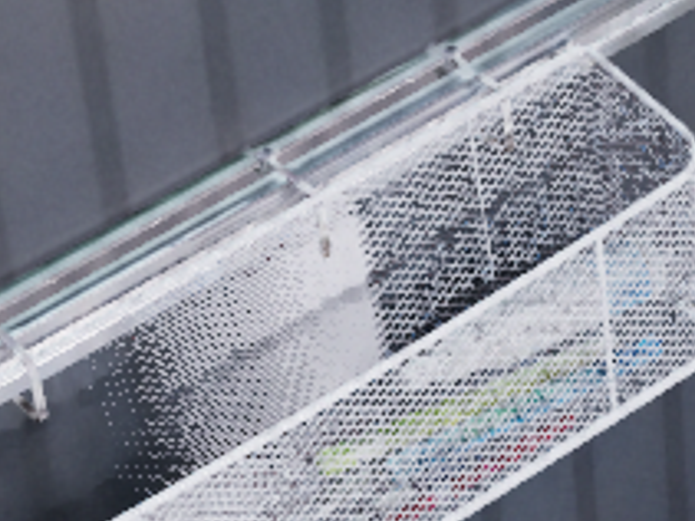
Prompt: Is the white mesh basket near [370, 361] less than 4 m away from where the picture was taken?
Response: yes

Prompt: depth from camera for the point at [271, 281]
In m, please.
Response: 1.53 m

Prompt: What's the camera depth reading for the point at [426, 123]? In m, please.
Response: 1.57 m

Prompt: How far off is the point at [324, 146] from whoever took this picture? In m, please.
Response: 1.55 m

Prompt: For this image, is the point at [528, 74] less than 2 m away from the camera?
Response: yes

